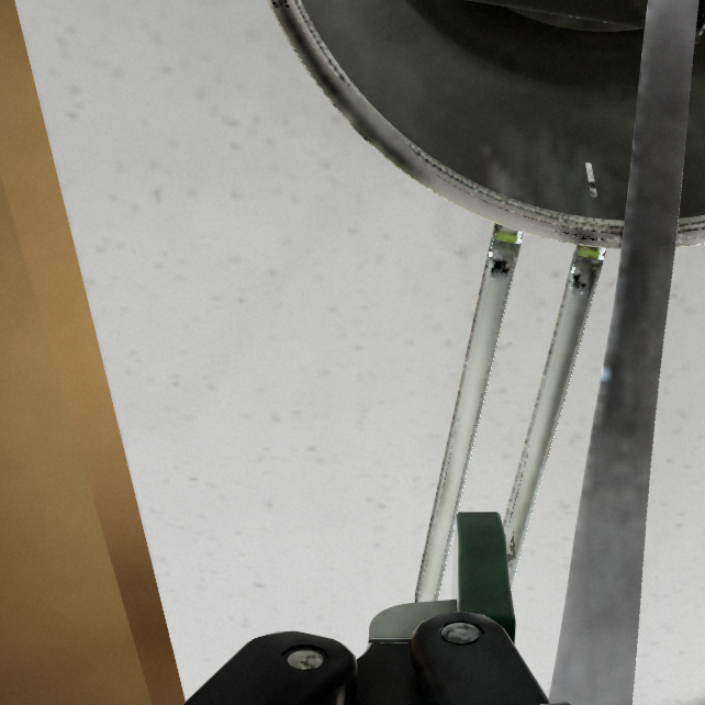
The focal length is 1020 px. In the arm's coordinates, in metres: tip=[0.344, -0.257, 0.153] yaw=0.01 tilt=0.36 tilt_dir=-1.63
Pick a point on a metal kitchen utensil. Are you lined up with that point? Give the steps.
Metal kitchen utensil: pixel (620, 400)
Where the gripper would land: (538, 108)
Offset right in the image ≈ 0.016 m
Offset up in the image ≈ -0.023 m
Image right, in the arm's axes = (cos(yaw), sin(yaw)) = (cos(0.01), sin(0.01)) = (1.000, 0.010)
Image up, in the arm's axes = (-sin(yaw), cos(yaw)) = (-0.010, 1.000)
Move = offset right × image right + offset up × image up = 0.016 × (1.000, 0.010) + (-0.023) × (-0.010, 1.000) = (0.016, -0.023) m
New position = tip + move = (0.344, -0.257) + (0.016, -0.023) = (0.360, -0.280) m
Length of the move = √(0.016² + (-0.023)²) = 0.028 m
Lined up (within 0.02 m)? 0.028 ≥ 0.02, so no
